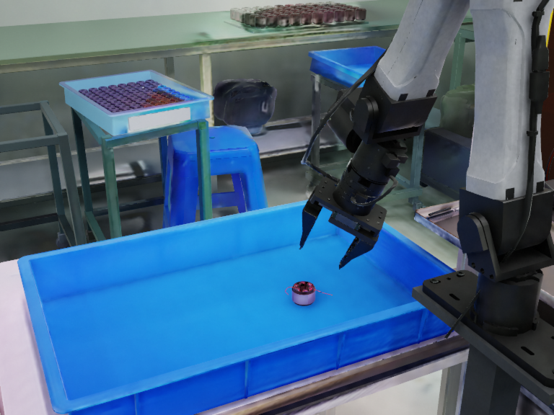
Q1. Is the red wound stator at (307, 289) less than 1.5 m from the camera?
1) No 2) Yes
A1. 2

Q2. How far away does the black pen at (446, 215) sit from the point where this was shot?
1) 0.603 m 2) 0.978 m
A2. 2

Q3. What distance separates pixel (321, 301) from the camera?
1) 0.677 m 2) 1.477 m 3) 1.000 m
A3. 3

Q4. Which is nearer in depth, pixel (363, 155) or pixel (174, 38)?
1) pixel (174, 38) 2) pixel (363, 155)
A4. 2

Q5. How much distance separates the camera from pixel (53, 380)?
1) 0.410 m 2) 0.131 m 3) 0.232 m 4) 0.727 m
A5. 4

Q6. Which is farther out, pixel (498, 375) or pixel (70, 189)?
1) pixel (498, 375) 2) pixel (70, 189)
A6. 2

